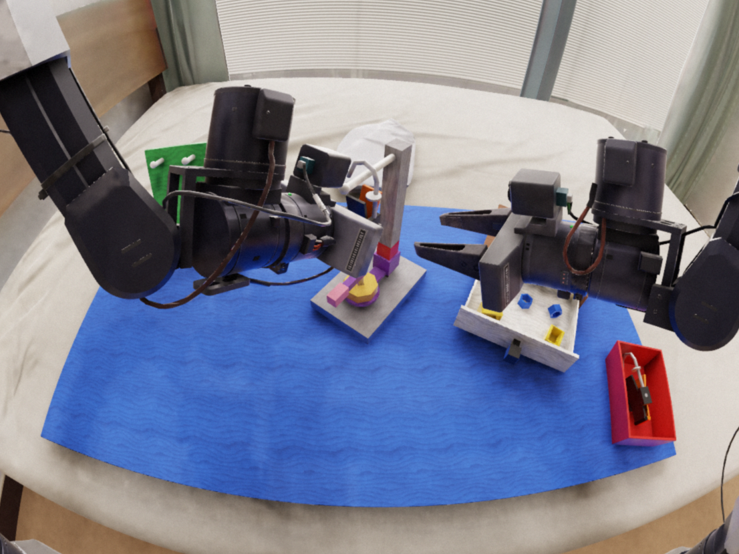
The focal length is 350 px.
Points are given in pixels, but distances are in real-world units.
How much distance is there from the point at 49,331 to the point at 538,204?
75.6cm

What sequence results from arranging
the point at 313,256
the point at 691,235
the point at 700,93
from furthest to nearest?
1. the point at 700,93
2. the point at 691,235
3. the point at 313,256

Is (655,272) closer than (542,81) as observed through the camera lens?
Yes

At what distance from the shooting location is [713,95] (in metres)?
0.917

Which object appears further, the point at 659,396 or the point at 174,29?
the point at 174,29

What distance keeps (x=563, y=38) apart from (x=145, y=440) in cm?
174.8

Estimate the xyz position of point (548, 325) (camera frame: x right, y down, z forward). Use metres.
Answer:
(0.267, 0.071, 0.469)

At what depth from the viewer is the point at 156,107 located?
1040mm

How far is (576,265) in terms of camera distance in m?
0.226

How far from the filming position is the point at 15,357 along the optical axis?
1.292ft

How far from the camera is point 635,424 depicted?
14.19 inches

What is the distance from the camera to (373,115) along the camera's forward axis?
979 millimetres

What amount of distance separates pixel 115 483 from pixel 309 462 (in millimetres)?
284

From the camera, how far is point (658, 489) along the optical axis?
0.322 metres

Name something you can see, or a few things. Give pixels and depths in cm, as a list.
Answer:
- stand (379, 310): 47.1 cm

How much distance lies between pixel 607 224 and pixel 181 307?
53.8cm

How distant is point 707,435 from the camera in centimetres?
36.3

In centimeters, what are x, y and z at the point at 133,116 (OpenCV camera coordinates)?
(-101.1, -68.7, 114.5)
